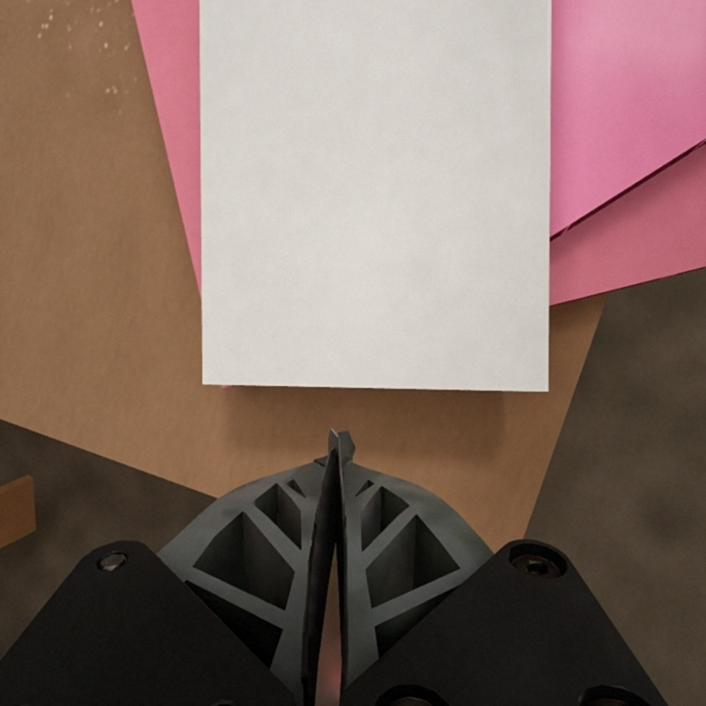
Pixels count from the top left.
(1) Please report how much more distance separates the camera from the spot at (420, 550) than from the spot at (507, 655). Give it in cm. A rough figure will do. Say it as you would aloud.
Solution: three centimetres
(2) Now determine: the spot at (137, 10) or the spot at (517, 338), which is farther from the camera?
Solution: the spot at (137, 10)
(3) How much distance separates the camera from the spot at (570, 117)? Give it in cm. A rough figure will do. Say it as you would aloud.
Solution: fifteen centimetres
